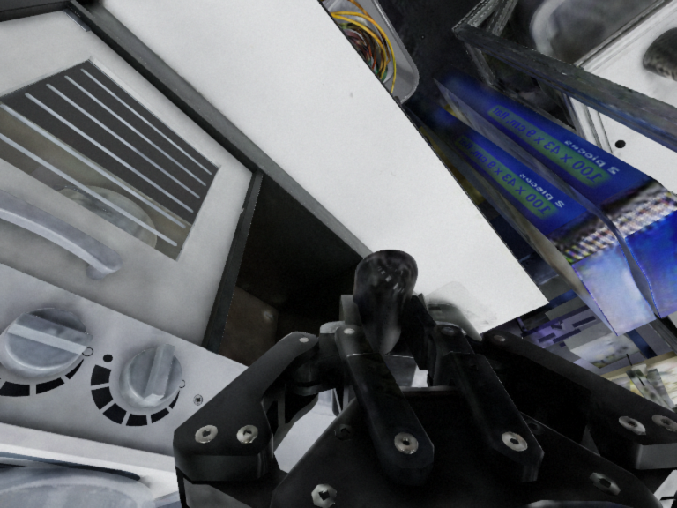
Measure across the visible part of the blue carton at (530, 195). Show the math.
Actual span ≈ 80.5 cm
Edge pixels: (452, 114), (650, 321)
Span in pixels = sqrt((650 - 452)^2 + (321 - 114)^2) = 286 px
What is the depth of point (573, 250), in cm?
64.8
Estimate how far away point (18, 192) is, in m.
0.240
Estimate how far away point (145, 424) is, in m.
0.223
